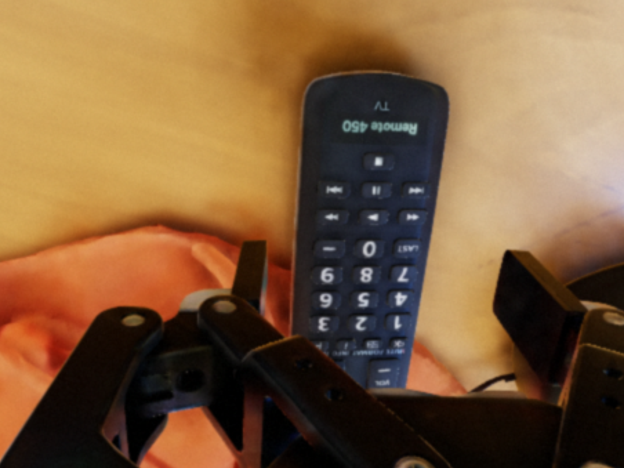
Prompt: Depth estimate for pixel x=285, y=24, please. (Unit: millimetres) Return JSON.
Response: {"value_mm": 182}

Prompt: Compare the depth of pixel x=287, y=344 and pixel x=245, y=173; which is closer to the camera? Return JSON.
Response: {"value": "pixel x=287, y=344"}

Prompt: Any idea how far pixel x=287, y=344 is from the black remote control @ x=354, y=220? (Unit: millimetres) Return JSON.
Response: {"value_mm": 102}

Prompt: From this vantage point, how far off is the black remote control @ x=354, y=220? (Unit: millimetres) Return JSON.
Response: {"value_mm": 195}

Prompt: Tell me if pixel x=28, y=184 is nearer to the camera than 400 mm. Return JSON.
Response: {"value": true}

